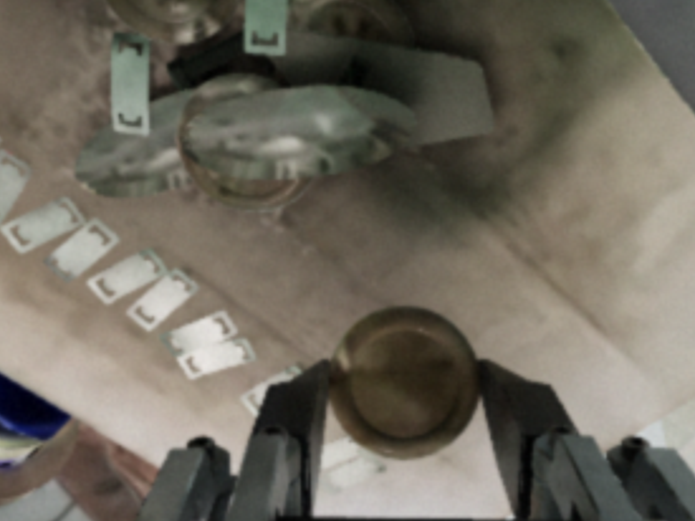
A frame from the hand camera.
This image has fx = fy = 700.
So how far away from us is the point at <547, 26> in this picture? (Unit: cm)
Somewhere near 20.4 centimetres.
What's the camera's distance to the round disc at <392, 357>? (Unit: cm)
Somewhere near 19.1 centimetres.
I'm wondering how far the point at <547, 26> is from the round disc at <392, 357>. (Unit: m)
Somewhere around 0.104 metres.
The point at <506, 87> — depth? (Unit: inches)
8.4 inches or so.
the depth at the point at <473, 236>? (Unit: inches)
9.3 inches.
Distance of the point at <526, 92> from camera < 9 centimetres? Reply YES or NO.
NO
